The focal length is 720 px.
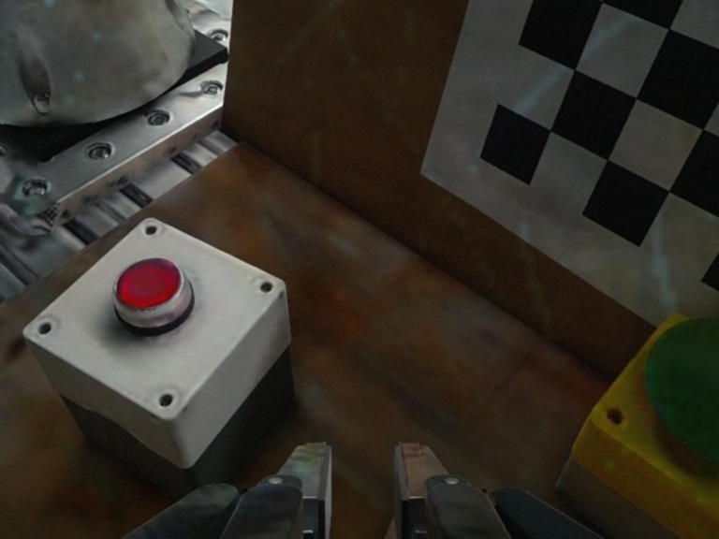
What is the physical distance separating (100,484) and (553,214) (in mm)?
241

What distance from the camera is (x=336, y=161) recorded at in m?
0.425

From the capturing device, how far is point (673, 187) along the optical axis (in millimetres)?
302

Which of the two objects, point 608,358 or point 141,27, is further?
point 141,27

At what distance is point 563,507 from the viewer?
316 millimetres

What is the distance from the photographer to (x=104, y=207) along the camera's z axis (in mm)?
435

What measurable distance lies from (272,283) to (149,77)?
231mm

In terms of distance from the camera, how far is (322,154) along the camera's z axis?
1.412ft

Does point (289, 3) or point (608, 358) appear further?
point (289, 3)

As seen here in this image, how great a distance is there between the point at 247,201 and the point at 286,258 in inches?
2.07

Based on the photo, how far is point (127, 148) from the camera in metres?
0.445

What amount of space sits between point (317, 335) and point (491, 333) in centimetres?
9.0

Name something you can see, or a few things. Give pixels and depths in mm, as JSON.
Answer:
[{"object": "box", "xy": [140, 349], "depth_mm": 266}]

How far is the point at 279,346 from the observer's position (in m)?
0.306

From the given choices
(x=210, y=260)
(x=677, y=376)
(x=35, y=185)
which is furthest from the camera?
(x=35, y=185)

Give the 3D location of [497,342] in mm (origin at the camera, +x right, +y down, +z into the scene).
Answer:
(71, 37, 373)

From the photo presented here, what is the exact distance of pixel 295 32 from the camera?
40.8 centimetres

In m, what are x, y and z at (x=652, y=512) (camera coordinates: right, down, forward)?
(0.111, 0.092, 0.273)
